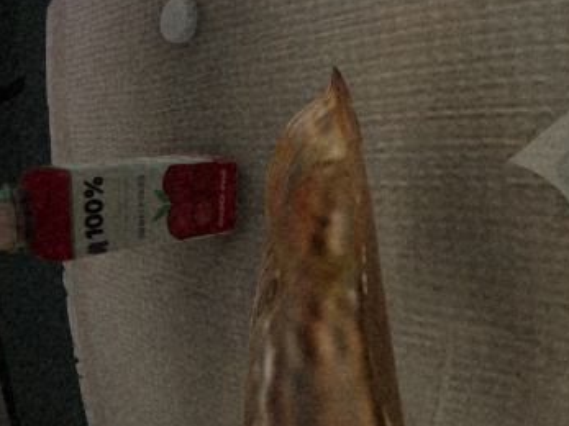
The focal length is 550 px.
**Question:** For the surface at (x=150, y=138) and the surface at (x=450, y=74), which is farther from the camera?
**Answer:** surface at (x=150, y=138)

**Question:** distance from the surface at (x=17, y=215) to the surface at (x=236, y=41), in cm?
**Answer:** 20.2

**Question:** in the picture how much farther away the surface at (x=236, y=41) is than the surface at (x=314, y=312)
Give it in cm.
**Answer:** 28.2

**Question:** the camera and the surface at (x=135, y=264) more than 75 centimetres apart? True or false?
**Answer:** false

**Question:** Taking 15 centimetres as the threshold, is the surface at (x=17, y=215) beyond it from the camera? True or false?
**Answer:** true

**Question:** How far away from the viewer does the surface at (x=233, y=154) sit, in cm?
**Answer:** 41.3

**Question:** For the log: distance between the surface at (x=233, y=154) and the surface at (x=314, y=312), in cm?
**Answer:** 30.7

